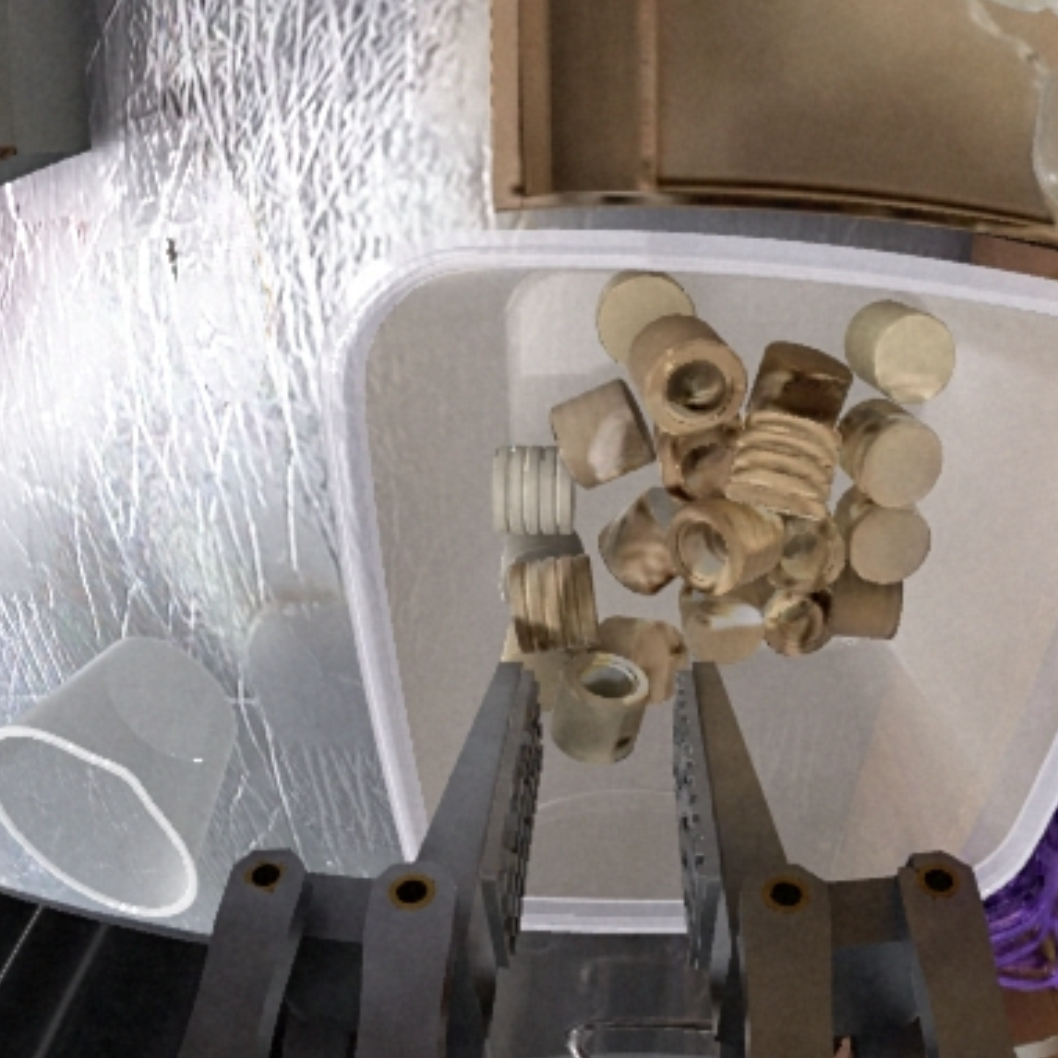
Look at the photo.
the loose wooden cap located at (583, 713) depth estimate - 14.6 centimetres.
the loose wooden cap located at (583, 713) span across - 1.8 centimetres.
